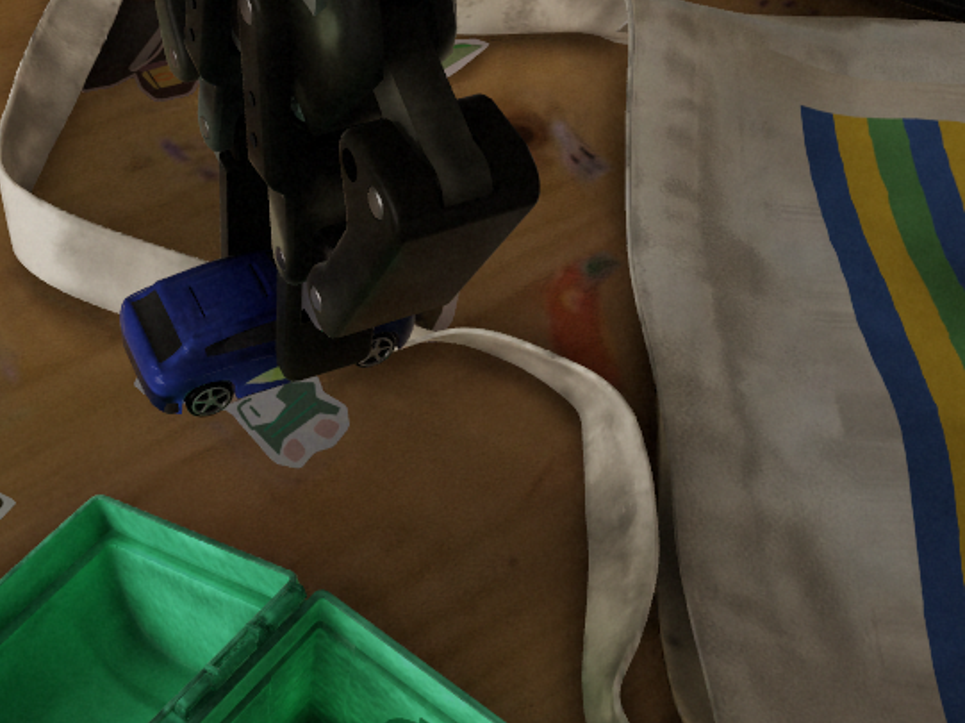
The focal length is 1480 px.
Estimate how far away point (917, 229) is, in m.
0.507
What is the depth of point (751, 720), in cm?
37.2
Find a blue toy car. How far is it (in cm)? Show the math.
Location: (206, 340)
Edges: (188, 269), (231, 399)
Size in the image = √((231 - 188)² + (399 - 269)²) = 137 px
True size ≈ 3.2 cm
Depth = focal length × true size / size in the image = 1480 × 3.2 / 137 = 34.6 cm
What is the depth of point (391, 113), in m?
0.250
